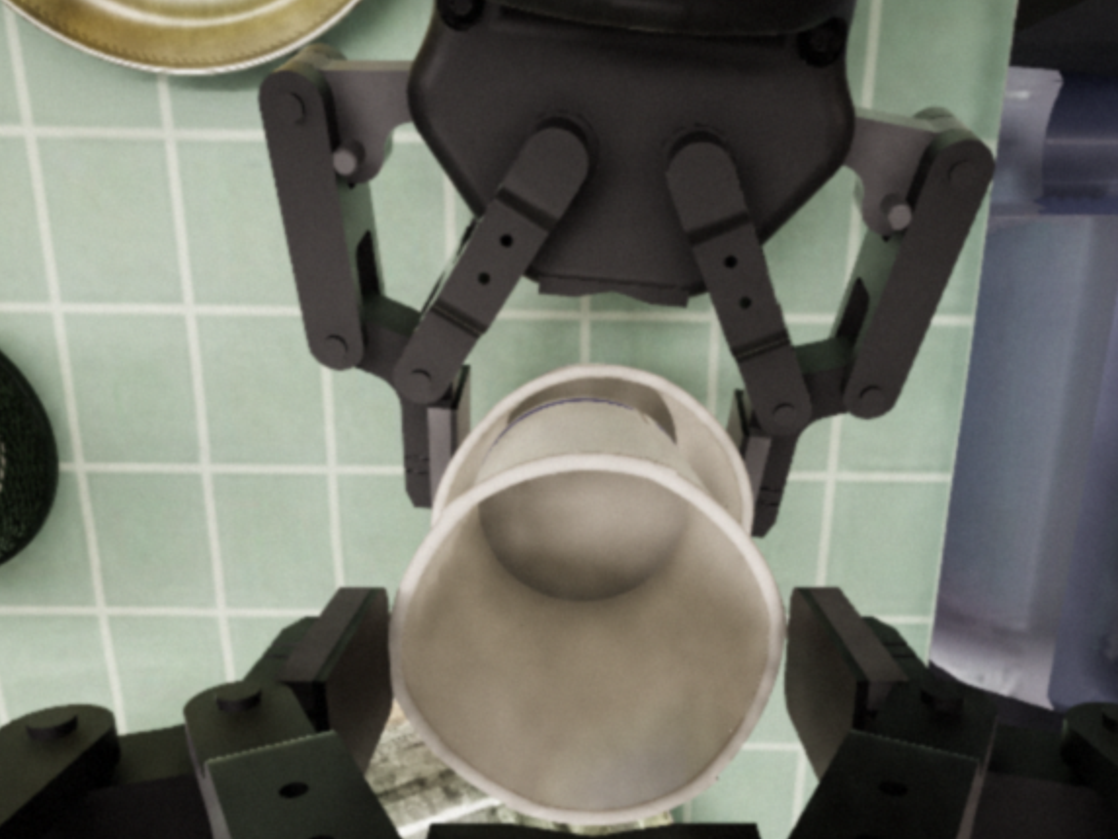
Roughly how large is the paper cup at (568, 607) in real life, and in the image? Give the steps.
Real size ≈ 6.3 cm
Edge pixels: (441, 509), (745, 743)
Size in the image = √((745 − 441)² + (743 − 509)²) = 384 px
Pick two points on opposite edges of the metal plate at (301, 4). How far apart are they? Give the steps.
Real size ≈ 9.1 cm
Edge pixels: (3, 2), (360, 2)
Size in the image = 360 − 3 = 357 px
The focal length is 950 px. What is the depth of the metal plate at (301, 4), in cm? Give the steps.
Distance = focal length × real size ÷ size in the image = 950 × 9.1 ÷ 357 = 24.2 cm
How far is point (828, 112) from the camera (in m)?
0.172
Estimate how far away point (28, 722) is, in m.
0.101
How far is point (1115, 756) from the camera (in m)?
0.098
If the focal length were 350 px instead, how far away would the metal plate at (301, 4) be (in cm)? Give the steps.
Distance = focal length × real size ÷ size in the image = 350 × 9.1 ÷ 357 = 8.9 cm
